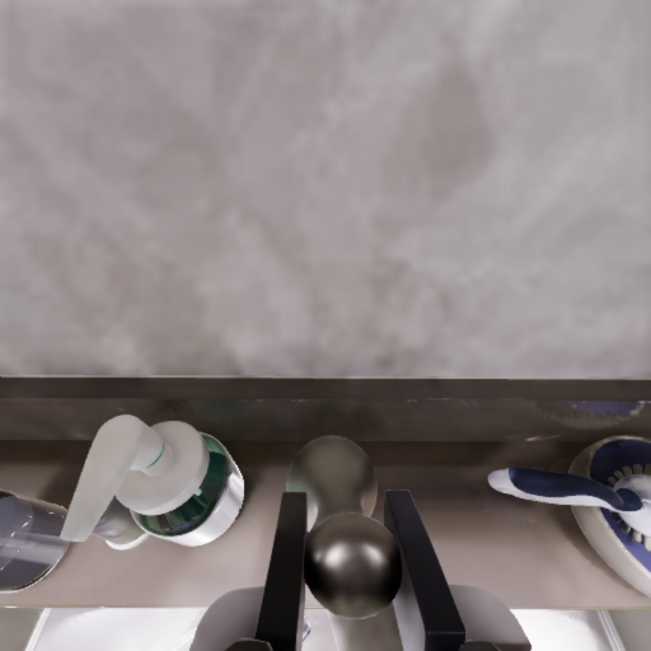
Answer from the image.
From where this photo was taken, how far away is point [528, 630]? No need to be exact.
36 cm.
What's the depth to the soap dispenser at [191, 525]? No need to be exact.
21 cm.
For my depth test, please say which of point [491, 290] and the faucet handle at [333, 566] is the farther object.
Point [491, 290].
